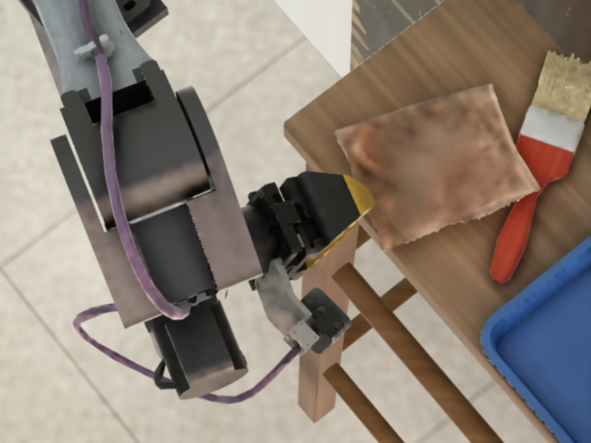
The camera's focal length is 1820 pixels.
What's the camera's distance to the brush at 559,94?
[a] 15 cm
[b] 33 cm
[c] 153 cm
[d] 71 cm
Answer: c
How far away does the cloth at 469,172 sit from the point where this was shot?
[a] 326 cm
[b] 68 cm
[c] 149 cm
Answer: c
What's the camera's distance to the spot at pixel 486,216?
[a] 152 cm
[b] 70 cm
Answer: a
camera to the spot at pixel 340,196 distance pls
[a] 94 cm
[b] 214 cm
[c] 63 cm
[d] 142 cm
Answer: d
